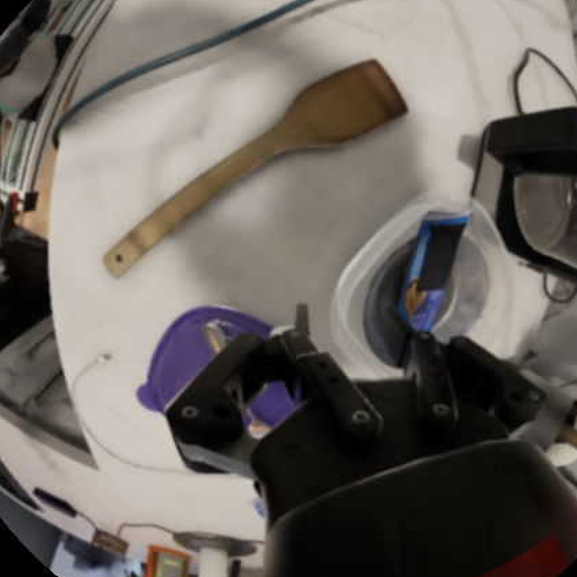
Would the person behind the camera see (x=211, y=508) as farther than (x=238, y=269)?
Yes

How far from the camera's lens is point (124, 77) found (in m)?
0.132

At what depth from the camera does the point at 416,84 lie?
0.566ft

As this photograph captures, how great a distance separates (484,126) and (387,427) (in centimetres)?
29.0

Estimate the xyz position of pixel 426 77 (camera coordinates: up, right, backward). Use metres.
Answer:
(0.194, 0.124, -0.170)

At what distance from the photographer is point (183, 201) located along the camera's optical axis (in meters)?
0.191

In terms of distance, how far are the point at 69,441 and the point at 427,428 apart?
26.42 inches

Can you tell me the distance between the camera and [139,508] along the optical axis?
365 mm

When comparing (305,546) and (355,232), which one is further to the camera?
(355,232)

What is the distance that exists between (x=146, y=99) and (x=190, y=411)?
23.5cm

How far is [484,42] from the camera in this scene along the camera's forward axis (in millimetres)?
147

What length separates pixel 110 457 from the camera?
302 millimetres

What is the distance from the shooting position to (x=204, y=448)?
66mm

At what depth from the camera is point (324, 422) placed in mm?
72

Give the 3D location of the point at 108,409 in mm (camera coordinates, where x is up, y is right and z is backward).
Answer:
(-155, -232, -267)

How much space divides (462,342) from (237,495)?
41.5cm

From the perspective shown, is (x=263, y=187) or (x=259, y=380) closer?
(x=259, y=380)
